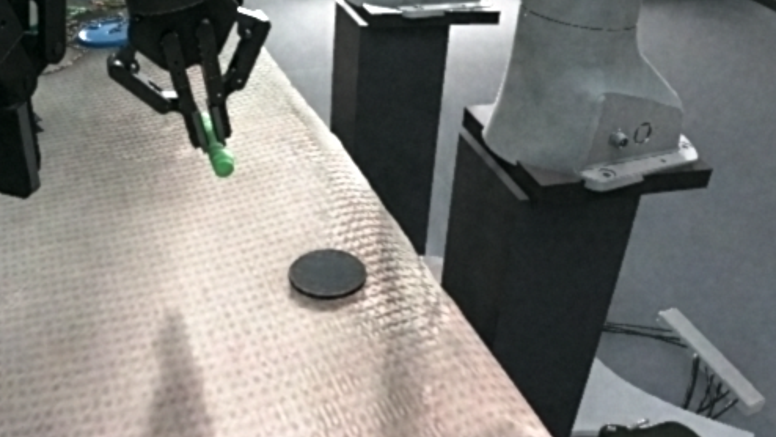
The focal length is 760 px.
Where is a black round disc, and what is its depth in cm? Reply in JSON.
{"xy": [327, 277], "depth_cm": 54.4}
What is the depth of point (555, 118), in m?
0.66
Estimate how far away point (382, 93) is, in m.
1.10
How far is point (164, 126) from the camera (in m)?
0.71
